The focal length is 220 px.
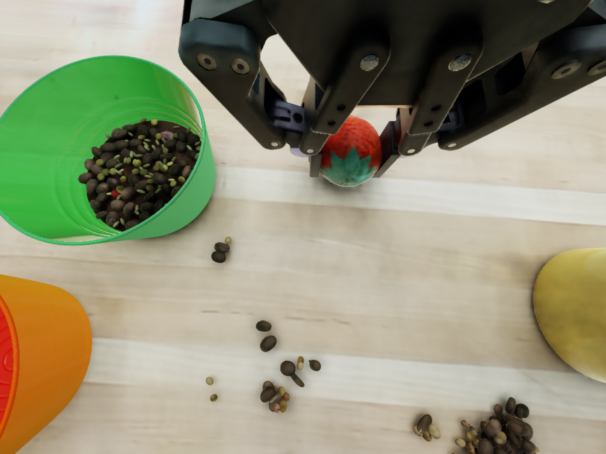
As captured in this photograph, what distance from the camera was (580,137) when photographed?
18.1cm

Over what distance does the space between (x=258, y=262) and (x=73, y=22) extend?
0.287 metres

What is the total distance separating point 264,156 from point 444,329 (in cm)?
18.4

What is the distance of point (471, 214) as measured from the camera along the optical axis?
16.7cm

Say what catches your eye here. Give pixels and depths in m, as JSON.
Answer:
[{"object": "bean", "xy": [483, 446], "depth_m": 0.128}, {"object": "green bowl", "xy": [32, 149], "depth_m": 0.134}]

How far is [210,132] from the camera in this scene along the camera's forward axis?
0.588ft

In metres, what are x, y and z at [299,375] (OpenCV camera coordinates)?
(-0.003, 0.099, 0.143)

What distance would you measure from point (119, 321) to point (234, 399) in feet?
0.312

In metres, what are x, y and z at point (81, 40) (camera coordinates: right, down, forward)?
(-0.203, -0.171, 0.197)

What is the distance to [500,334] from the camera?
14.9 centimetres

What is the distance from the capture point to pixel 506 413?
0.140m

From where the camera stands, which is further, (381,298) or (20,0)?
(20,0)

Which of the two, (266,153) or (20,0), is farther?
(20,0)

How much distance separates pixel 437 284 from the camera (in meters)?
0.156

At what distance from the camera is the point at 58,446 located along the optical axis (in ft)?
0.439

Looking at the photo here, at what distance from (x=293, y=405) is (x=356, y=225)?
0.128m

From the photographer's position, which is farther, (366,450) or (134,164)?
(134,164)

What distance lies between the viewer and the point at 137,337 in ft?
0.482
